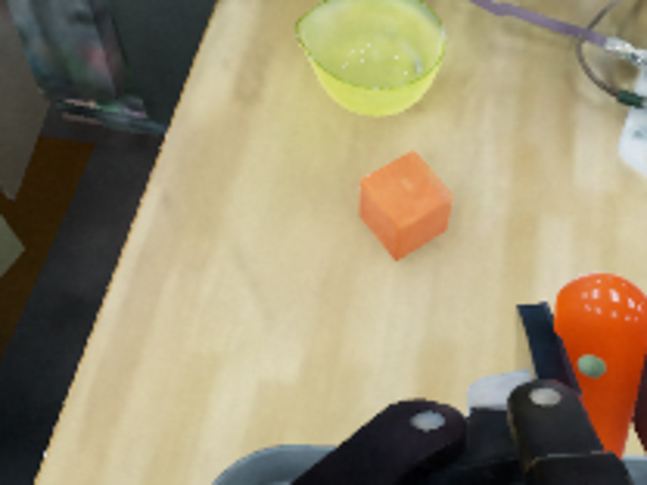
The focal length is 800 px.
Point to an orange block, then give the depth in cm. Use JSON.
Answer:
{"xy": [396, 191], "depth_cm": 57.9}

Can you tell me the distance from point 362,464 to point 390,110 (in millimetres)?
561

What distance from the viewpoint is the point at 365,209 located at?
606 millimetres

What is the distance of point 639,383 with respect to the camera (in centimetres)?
14.7

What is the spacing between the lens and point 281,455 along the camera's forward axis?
1.284 ft

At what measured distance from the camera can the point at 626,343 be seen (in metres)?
0.139

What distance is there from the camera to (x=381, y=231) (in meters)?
0.600

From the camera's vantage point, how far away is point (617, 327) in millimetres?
138

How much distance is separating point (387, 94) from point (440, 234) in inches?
4.62

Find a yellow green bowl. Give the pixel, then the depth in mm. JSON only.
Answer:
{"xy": [356, 38], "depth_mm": 703}

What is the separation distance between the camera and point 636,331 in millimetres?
138

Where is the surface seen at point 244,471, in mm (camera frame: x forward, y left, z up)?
(391, 35, -108)

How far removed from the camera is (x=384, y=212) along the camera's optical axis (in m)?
0.574

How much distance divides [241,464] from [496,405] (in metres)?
0.272

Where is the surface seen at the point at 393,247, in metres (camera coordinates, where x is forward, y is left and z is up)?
(0.594, -0.055, -0.004)
